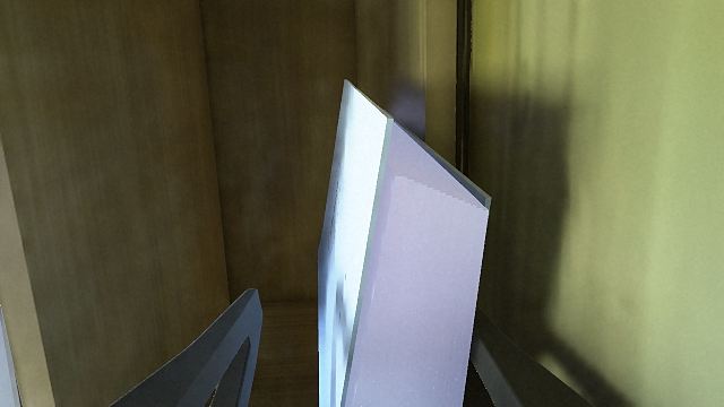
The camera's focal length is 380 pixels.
Please estimate the fingertips' distance from the spot at (20, 26). Roughly is fine. Say it as you would aloud.
fifteen centimetres

Ignoring left-right and up-down, how far ahead of the fingers along the gripper's pointing direction is the spot at (181, 87)? Roughly is fine. Say it as you would aloud.
twenty centimetres

Tool tip moves 5 centimetres along its heading. Still short of the spot at (491, 159) afterwards? (yes/no)
no

Need to know: does aligning with the spot at (181, 87) require a leftward move of the jaws? (yes/no)
yes

How far left or right of the fingertips is the spot at (491, 159)? Roughly is fine. Say it as you would aloud.
five centimetres right

